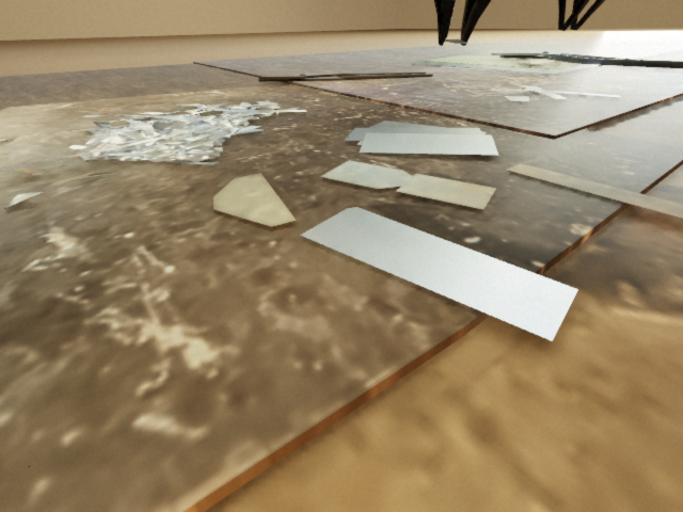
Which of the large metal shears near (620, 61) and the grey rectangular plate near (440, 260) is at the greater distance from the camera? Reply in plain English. From the camera's viewpoint, the farther of the large metal shears near (620, 61) and the grey rectangular plate near (440, 260) is the large metal shears.
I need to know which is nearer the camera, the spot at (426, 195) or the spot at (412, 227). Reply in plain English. Between the spot at (426, 195) and the spot at (412, 227), the one that comes first in depth is the spot at (412, 227).
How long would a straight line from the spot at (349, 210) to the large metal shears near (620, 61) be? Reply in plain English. The estimated distance from the large metal shears near (620, 61) to the spot at (349, 210) is 1056 mm.
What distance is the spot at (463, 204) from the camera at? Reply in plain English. The camera sees the spot at (463, 204) at a depth of 248 mm.
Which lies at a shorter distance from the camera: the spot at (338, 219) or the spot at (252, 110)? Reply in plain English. In the depth comparison of the spot at (338, 219) and the spot at (252, 110), the closer one is the spot at (338, 219).
